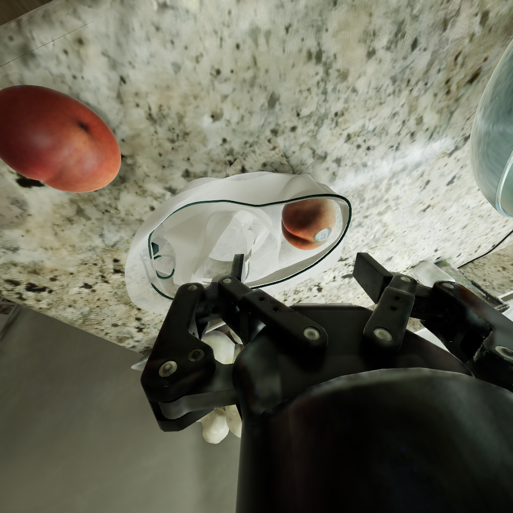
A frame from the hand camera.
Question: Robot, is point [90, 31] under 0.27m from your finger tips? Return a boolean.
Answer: true

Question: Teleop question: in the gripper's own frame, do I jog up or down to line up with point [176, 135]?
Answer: up

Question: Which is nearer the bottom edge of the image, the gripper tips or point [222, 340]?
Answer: point [222, 340]

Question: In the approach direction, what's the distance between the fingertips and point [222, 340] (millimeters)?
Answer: roughly 109mm

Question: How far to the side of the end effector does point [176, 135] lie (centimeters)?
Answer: left 10.7cm

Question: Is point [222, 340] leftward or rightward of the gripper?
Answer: left

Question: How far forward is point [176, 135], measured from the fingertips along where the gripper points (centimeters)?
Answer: roughly 5.1cm

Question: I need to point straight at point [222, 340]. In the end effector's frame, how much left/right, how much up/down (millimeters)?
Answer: left 98mm and down 221mm

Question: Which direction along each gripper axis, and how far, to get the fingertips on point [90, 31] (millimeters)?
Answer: left 142mm, up 151mm and forward 23mm

